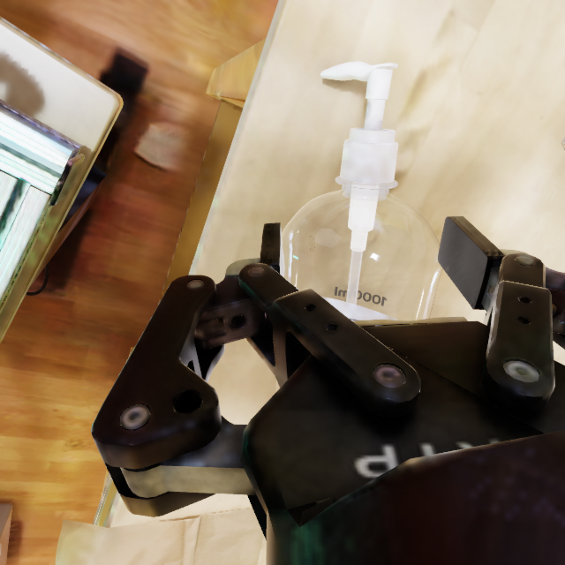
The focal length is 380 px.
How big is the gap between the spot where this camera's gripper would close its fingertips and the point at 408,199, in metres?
0.123

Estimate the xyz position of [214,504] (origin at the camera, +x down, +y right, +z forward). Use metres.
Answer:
(0.215, -0.066, 0.368)

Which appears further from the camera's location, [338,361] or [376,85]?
[376,85]

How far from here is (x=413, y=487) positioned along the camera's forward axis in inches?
1.64

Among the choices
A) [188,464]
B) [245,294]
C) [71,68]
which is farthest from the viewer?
[71,68]

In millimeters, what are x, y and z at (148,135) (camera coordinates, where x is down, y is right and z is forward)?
(-390, -355, 1010)

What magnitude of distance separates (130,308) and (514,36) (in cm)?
118.7

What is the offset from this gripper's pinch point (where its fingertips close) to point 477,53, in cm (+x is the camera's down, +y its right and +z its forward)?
(-12.2, 8.8, 6.8)

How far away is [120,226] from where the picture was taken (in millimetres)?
1095

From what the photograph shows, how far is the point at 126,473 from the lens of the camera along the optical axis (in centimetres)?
7.5

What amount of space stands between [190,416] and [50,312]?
1285 mm

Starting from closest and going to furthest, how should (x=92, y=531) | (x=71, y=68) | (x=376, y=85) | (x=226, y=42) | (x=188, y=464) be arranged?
1. (x=188, y=464)
2. (x=376, y=85)
3. (x=71, y=68)
4. (x=92, y=531)
5. (x=226, y=42)

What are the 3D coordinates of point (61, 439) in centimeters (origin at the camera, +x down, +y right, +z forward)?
(56.6, -79.9, 137.4)

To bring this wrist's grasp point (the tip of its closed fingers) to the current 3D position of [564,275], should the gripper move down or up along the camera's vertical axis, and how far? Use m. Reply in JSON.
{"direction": "down", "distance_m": 0.019}

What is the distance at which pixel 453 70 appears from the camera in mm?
238

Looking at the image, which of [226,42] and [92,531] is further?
[226,42]

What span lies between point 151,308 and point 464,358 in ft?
4.066

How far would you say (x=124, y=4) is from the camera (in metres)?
0.879

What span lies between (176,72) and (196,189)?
351 mm

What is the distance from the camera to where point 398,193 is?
0.877 feet

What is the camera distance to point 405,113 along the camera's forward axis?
0.243 m

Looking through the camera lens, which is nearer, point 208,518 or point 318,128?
point 318,128

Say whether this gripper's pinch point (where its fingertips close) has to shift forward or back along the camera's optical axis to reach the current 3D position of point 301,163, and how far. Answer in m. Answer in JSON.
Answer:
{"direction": "forward", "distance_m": 0.073}

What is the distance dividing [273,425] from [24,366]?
1.429m

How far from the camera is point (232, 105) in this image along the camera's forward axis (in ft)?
2.592

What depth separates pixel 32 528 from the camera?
1531mm

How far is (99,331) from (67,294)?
0.512 feet
